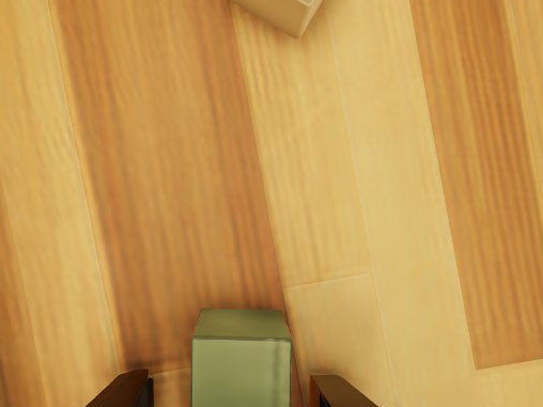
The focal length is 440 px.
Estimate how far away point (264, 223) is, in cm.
15.1
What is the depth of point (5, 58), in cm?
15.2
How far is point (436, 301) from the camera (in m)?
0.150
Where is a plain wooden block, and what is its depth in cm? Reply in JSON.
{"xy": [274, 8], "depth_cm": 13.4}
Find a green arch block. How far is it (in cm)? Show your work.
Location: (248, 393)
Edges: (190, 377), (291, 377)
Size in pixels = 291 - 190 = 101 px
Real size: about 2.8 cm
Distance from the camera = focal length * real size / size in pixels = 440 * 2.8 / 101 = 12.2 cm
